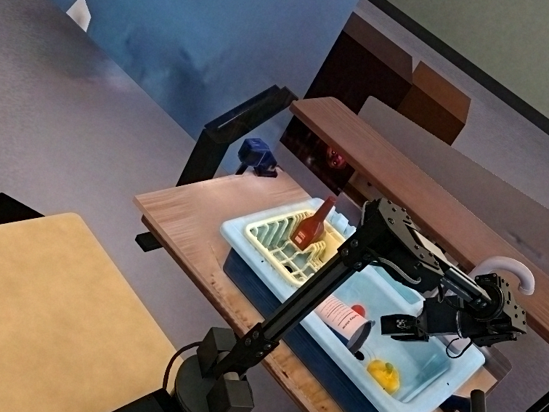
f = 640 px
Can you measure the surface at (x=425, y=269) to the blue clamp located at (x=254, y=150) (inches)?

25.6

Depth of the blue clamp located at (x=254, y=150) from the viewer (inches)?

48.2

How far does the yellow dish rack located at (x=326, y=247) sit from the grey faucet spout located at (x=518, y=269) (inches)?

11.7

What is the distance between the camera and the grey faucet spout located at (x=518, y=269) (inches)?

37.6

What's the distance to the reddish-brown bottle located at (x=304, y=232) from the camera position (inches)?

41.6

For the surface at (x=377, y=332) and the surface at (x=425, y=269), how much farther from the camera is the first (inches)?

16.4

Please identify which of the surface at (x=25, y=227) and the surface at (x=55, y=377) is nearest the camera.

surface at (x=55, y=377)

How far from the camera would you say the yellow dish rack located at (x=326, y=247) is (inches)?

42.6

